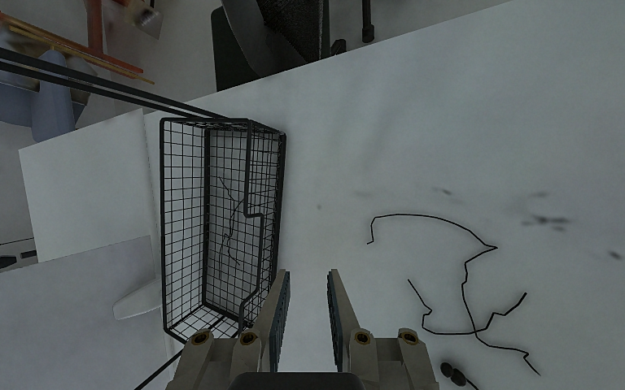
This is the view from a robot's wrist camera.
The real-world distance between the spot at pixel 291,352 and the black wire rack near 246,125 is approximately 0.26 m.
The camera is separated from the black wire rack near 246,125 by 0.19 m.
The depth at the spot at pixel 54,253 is 0.52 m.
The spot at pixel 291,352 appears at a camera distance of 0.24 m.
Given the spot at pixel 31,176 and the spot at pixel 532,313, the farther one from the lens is the spot at pixel 31,176.
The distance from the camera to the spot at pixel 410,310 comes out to 0.18 m.
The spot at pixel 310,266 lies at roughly 0.22 m from the camera.
